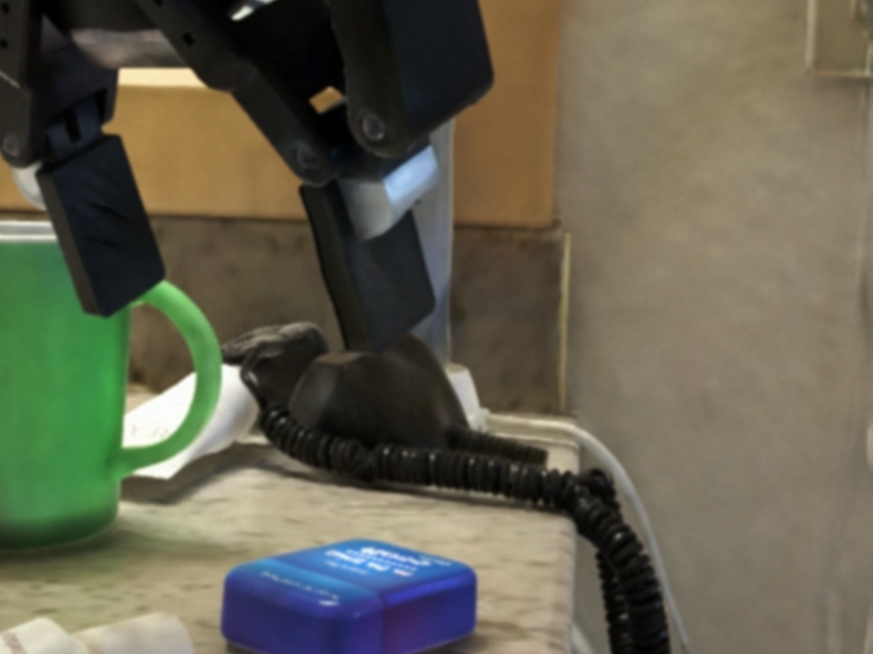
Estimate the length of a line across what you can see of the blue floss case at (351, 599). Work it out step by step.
True size ≈ 5.9 cm
Endpoints: (222, 604), (476, 596)
Apparent size = √((476 - 222)² + (604 - 596)²) = 254 px
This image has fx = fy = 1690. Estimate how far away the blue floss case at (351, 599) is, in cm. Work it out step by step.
Distance = focal length · true size / apparent size = 1690 · 5.9 / 254 = 39.3 cm
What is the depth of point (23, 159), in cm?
36.3
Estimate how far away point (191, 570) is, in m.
0.447
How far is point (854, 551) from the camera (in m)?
0.719
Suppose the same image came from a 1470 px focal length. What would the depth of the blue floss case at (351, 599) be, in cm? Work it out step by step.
Distance = focal length · true size / apparent size = 1470 · 5.9 / 254 = 34.1 cm
